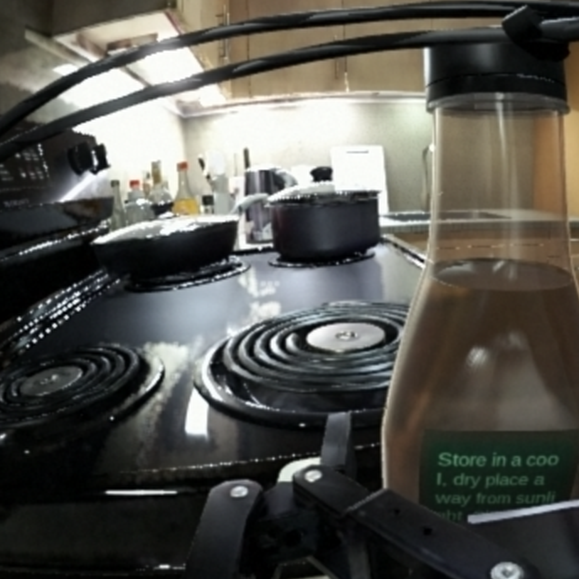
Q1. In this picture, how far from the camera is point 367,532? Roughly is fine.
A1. Approximately 3 in.

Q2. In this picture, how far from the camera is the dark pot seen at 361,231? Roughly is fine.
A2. Approximately 27 in.

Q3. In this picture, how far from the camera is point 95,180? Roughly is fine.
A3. Approximately 32 in.

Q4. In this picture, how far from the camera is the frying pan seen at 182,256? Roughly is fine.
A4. Approximately 26 in.

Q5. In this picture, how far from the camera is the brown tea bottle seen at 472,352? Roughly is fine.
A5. Approximately 4 in.

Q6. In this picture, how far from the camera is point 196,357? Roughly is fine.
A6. Approximately 14 in.

